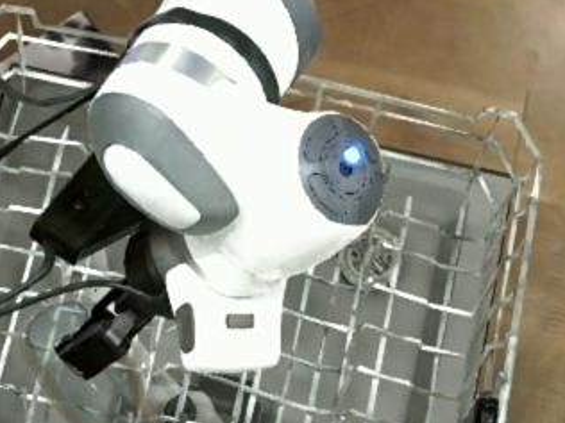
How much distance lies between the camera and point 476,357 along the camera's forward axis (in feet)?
7.084

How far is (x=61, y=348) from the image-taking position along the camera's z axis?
1392 millimetres

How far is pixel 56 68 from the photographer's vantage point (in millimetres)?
2358

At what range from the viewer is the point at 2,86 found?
4.088 ft

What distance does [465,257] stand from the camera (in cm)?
217.2

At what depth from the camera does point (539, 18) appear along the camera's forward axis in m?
2.546

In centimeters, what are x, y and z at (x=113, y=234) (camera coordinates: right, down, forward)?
(-11.1, 1.5, 125.4)

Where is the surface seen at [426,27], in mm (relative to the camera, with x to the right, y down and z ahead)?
(189, -242, 2528)

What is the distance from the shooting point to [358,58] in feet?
8.213

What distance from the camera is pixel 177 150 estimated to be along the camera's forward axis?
1.139 meters

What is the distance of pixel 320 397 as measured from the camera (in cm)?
214.2
